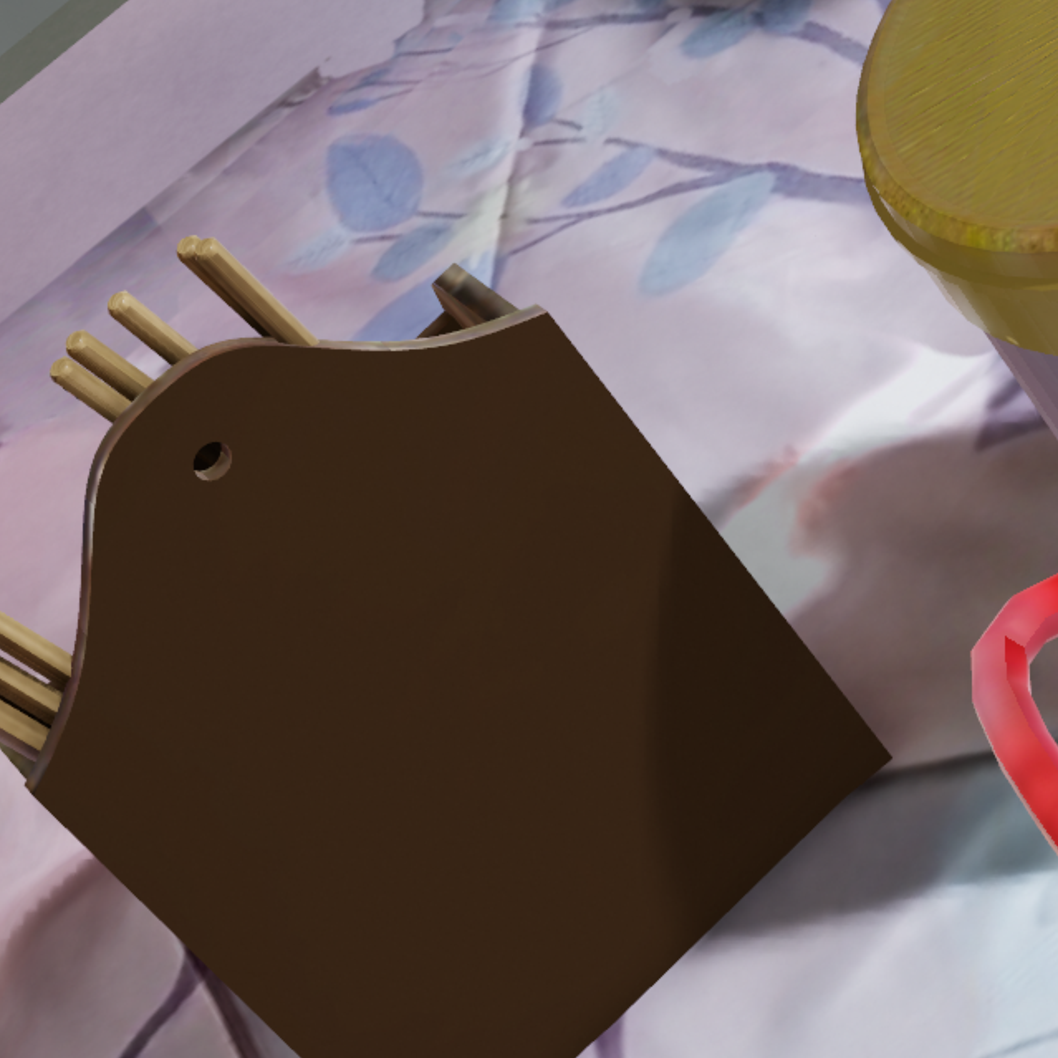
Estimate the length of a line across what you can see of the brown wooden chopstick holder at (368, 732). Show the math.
Actual span: about 13.9 cm
Opposite edges: (160, 921), (651, 445)
Apparent span = sqrt((651 - 160)^2 + (921 - 445)^2) = 684 px
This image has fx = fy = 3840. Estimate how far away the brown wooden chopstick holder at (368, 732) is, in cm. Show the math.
Depth = focal length * actual span / apparent span = 3840 * 13.9 / 684 = 78.0 cm
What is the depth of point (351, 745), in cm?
77.9
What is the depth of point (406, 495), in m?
0.761
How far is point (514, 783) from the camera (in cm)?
80.4
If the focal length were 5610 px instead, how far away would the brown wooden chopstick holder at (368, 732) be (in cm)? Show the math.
Depth = focal length * actual span / apparent span = 5610 * 13.9 / 684 = 114.0 cm
